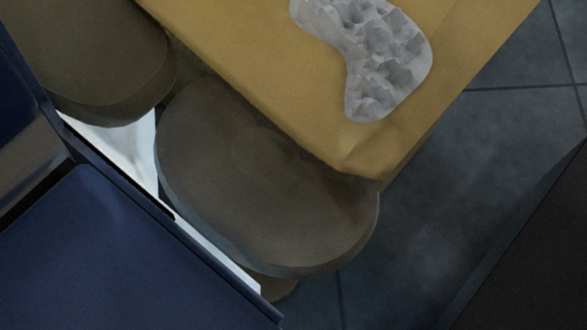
> Let me know the depth of the surface at (x=444, y=96). Roughly is fine.
78cm
> How far away does the surface at (x=266, y=14) sit from the point where this was shot? Roughly is fine.
80cm
> When you look at this photo, can you tell me which of the two, the crumpled wrapping at (x=392, y=72) or the surface at (x=562, y=283), is positioned farther away from the camera that took it?
the surface at (x=562, y=283)
> Range to the surface at (x=569, y=83)? Roughly is fine.
149cm
> Tell me how far into the scene the surface at (x=58, y=42) sits, measured from the camera. Roughly is fine.
78cm
